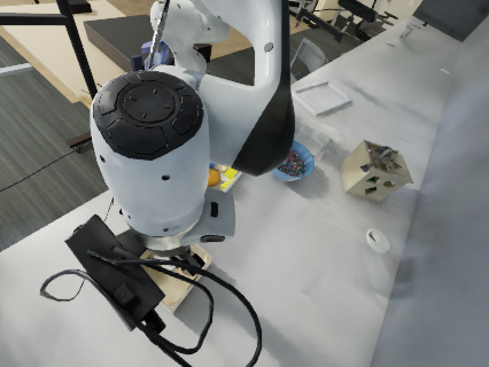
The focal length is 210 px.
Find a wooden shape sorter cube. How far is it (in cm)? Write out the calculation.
Location: (357, 185)
Edges: (343, 185), (401, 154)
Size in pixels = √((401 − 343)² + (185 − 154)²) = 66 px
Real size ≈ 22.6 cm
Depth = focal length × real size / size in pixels = 210 × 22.6 / 66 = 71.9 cm
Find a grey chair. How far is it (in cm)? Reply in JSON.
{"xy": [310, 49], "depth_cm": 148.8}
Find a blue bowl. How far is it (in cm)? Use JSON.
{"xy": [304, 153], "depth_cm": 77.9}
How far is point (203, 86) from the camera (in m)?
0.211
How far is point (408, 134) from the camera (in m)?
1.143
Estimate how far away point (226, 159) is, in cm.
23.6
